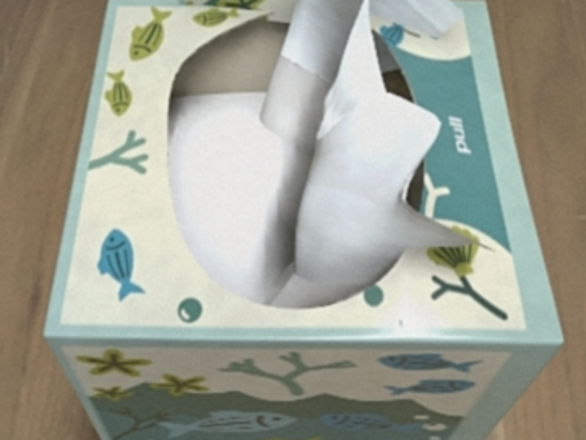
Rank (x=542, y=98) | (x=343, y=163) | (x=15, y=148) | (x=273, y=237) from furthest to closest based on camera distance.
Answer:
1. (x=542, y=98)
2. (x=15, y=148)
3. (x=273, y=237)
4. (x=343, y=163)

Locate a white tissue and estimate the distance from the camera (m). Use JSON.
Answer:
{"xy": [341, 257], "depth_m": 0.166}

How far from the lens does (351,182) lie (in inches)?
5.73

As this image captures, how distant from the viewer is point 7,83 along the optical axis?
49.2 centimetres

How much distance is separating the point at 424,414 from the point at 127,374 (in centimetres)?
8.1

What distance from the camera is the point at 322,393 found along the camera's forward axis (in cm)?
19.0

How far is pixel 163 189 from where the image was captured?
0.18m

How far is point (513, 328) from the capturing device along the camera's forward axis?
161 mm

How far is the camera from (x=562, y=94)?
50.0 cm

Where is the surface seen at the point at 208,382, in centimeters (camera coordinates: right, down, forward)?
(-2.1, 4.0, 18.1)

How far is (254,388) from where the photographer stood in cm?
18.6

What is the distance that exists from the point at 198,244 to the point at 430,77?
0.08m

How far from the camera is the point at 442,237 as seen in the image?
0.16m

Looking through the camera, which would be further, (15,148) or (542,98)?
(542,98)

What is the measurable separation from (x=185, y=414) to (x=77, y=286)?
0.06 meters

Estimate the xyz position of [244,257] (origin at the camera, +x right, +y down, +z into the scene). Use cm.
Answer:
(-1.4, 1.0, 20.7)

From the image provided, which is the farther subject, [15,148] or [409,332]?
[15,148]

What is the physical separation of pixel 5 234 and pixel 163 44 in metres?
0.26
